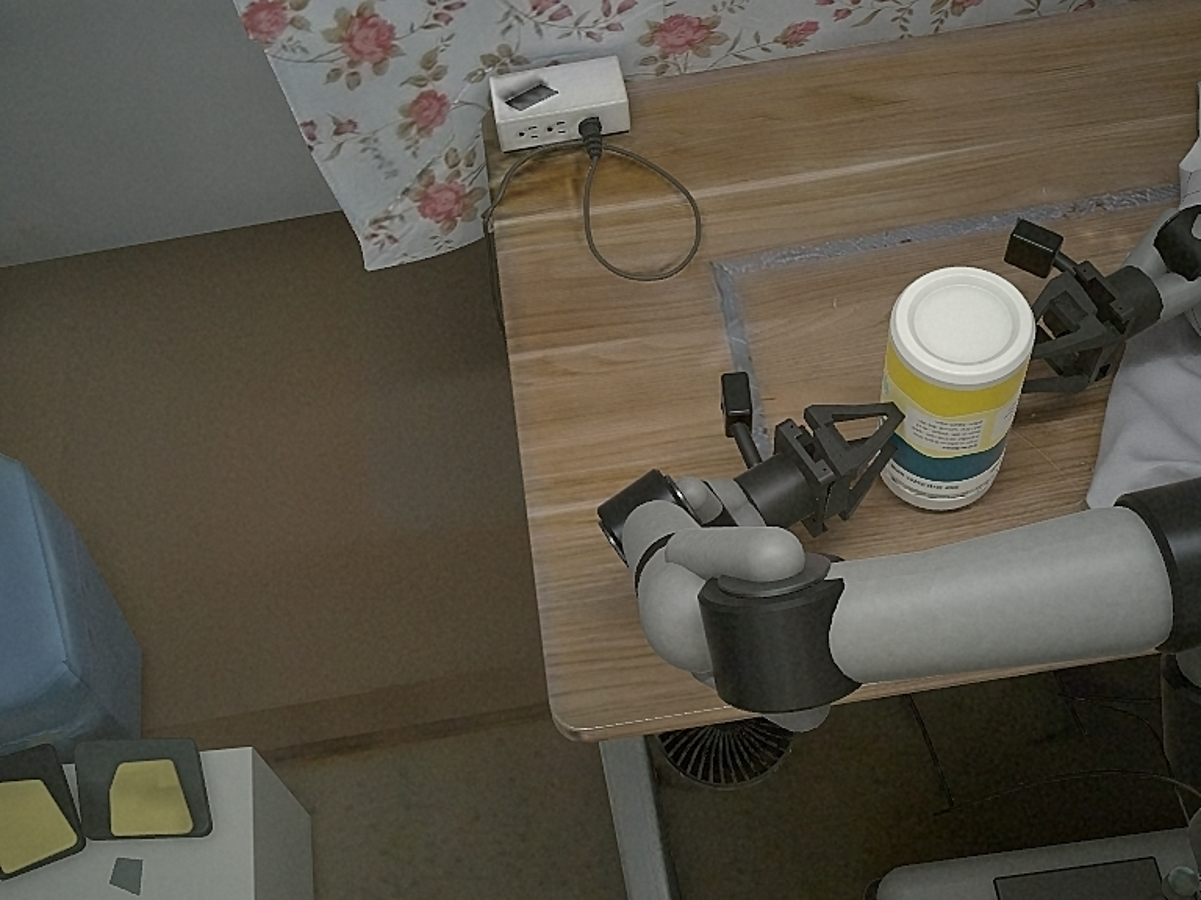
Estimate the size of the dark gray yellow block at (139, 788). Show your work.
Physical size ≈ 16.0 cm
Endpoints: (78, 790), (206, 786)
Size in pixels = √((206 - 78)² + (790 - 786)²) = 128 px
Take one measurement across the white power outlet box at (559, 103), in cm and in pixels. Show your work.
Physical size ≈ 14.0 cm
Endpoints: (494, 115), (626, 92)
Size in pixels = √((626 - 494)² + (115 - 92)²) = 134 px
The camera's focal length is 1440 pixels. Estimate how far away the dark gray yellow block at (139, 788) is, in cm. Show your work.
Distance = focal length · physical size / size in pixels = 1440 · 16.0 / 128 = 180.0 cm
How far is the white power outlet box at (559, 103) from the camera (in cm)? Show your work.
Distance = focal length · physical size / size in pixels = 1440 · 14.0 / 134 = 150.4 cm
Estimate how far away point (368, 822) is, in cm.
205.4
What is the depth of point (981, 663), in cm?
75.5
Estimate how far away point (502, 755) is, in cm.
209.0
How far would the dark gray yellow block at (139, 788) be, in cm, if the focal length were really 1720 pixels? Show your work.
Distance = focal length · physical size / size in pixels = 1720 · 16.0 / 128 = 215.0 cm
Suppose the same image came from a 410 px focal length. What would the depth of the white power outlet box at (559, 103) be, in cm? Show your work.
Distance = focal length · physical size / size in pixels = 410 · 14.0 / 134 = 42.8 cm
